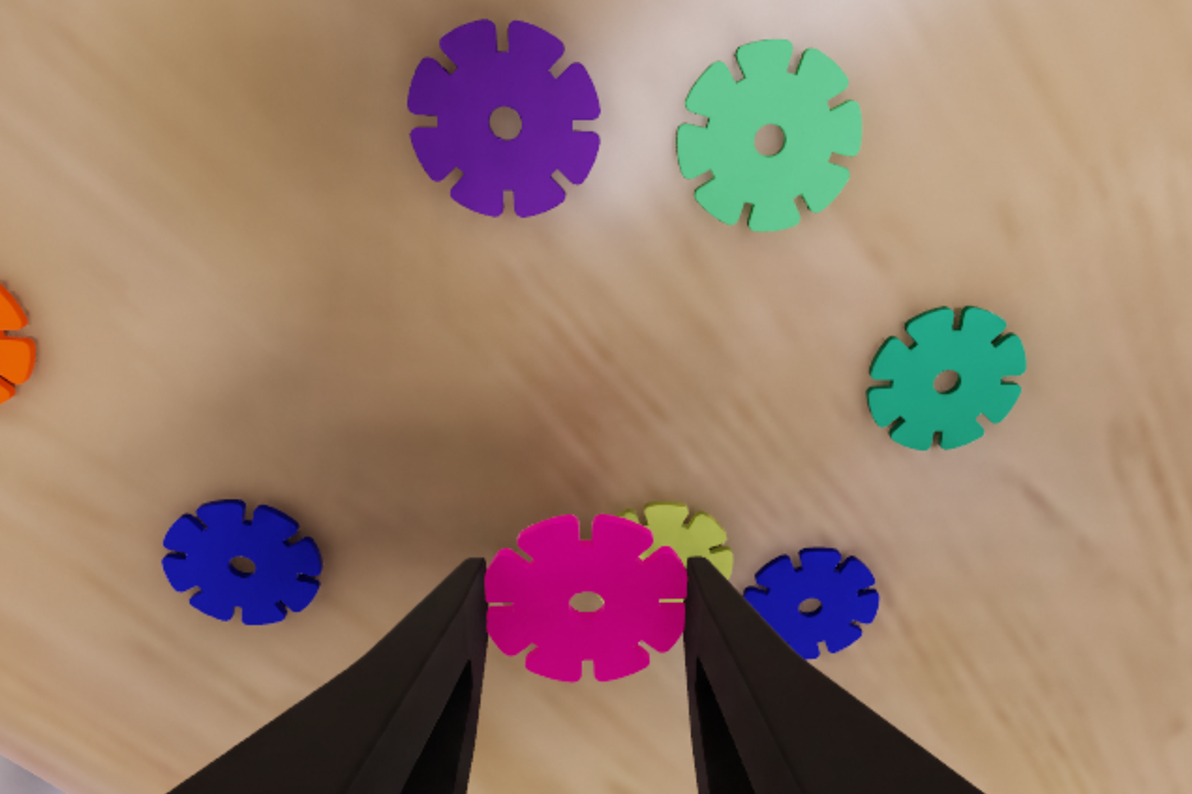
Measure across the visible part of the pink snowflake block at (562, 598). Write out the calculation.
Actual span ~ 3.1 cm
Edge pixels: (486, 598), (684, 598)
Span in pixels = 684 - 486 = 198 px
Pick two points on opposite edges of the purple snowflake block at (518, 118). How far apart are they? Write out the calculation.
Actual span ~ 2.7 cm
Edge pixels: (437, 118), (598, 118)
Span in pixels = 598 - 437 = 161 px
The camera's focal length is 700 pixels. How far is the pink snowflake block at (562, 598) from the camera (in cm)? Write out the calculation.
Depth = focal length * actual span / span in pixels = 700 * 3.1 / 198 = 11.0 cm
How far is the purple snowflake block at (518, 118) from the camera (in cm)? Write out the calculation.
Depth = focal length * actual span / span in pixels = 700 * 2.7 / 161 = 11.7 cm
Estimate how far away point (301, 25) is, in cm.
11.5
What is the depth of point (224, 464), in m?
0.145
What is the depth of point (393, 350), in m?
0.138
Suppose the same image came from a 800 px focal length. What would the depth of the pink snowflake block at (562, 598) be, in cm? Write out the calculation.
Depth = focal length * actual span / span in pixels = 800 * 3.1 / 198 = 12.5 cm
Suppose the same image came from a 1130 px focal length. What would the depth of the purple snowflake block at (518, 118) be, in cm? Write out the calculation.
Depth = focal length * actual span / span in pixels = 1130 * 2.7 / 161 = 19.0 cm
